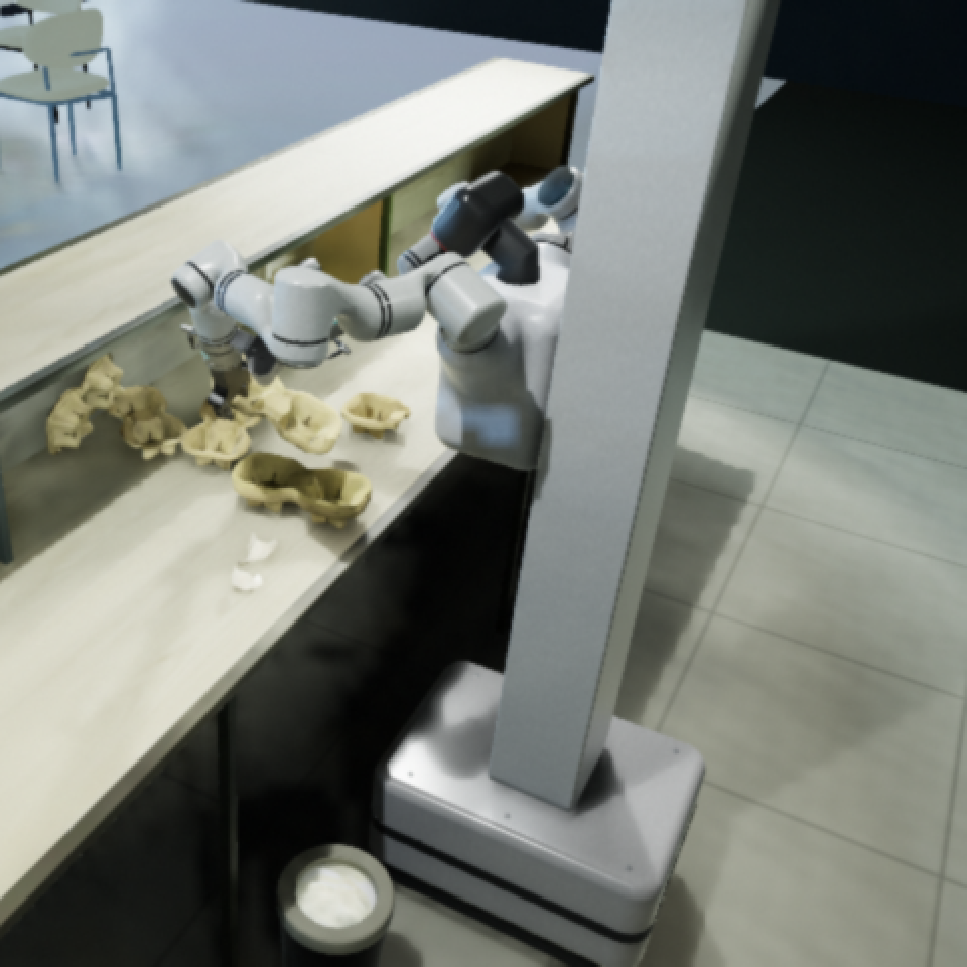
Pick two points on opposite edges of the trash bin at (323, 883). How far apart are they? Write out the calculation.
Actual size ≈ 18.4 cm
Opposite edges: (278, 905), (394, 905)
Size in the image = 394 − 278 = 116 px
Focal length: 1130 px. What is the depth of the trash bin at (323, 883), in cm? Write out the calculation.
Distance from the camera = focal length × actual size ÷ size in the image = 1130 × 18.4 ÷ 116 = 179.2 cm
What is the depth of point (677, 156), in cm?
135.4
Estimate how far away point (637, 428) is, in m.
1.543
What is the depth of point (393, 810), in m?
2.028
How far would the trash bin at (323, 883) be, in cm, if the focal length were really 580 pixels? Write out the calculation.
Distance from the camera = focal length × actual size ÷ size in the image = 580 × 18.4 ÷ 116 = 92.0 cm
